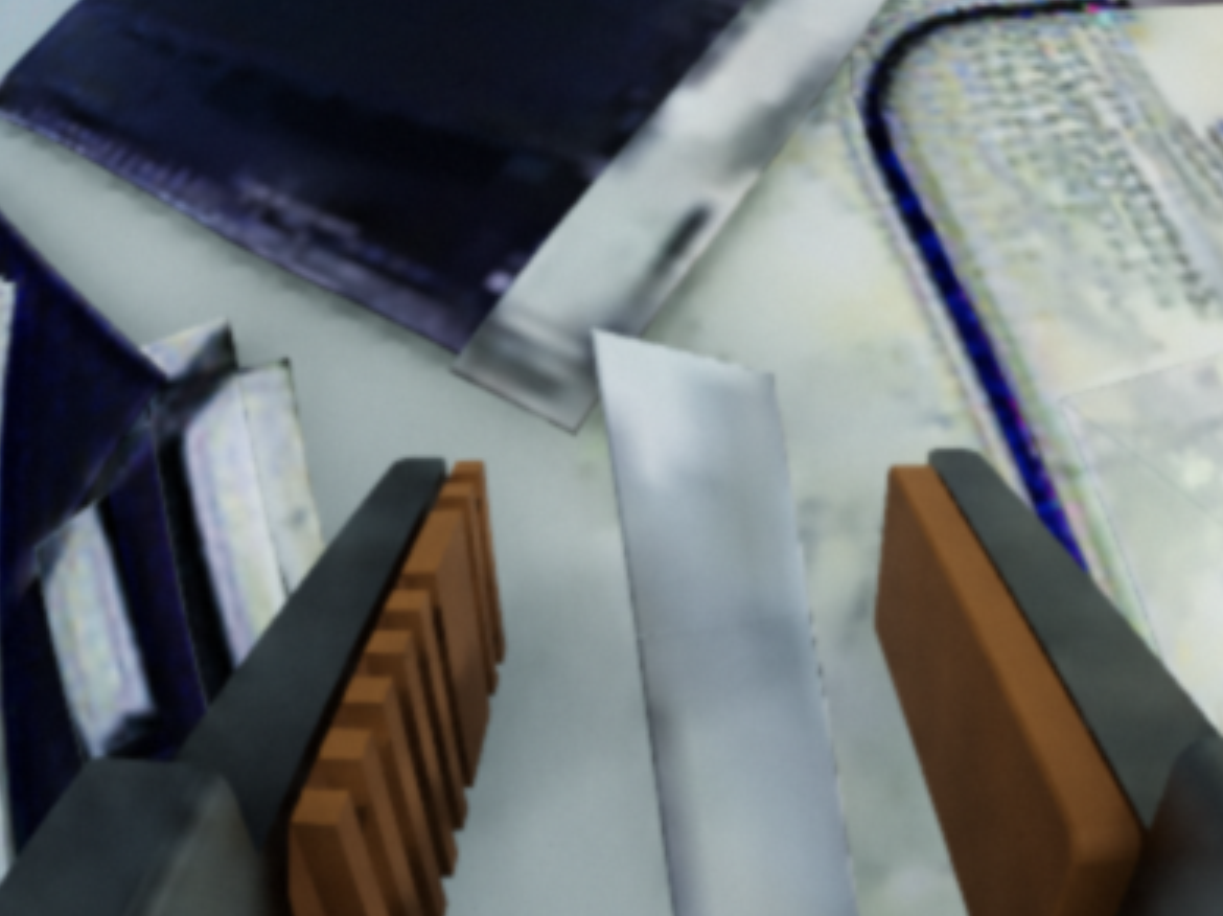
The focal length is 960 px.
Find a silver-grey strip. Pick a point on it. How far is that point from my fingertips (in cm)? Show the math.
Where the fingertips would meet: at (688, 551), depth: about 7.1 cm
Silver-grey strip: at (772, 876), depth: about 7.5 cm
Ahead = object depth - fingertip depth = 7.5 - 7.1 = 0.4 cm
Right of the fingertips: about 0.7 cm
Down from the fingertips: about 2.7 cm
Total distance = sqrt(ahead^2 + right^2 + down^2) = sqrt(0.4^2 + 0.7^2 + 2.7^2) = 2.8 cm
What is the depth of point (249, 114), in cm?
9.6
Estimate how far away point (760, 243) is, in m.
0.096
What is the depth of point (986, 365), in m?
0.092
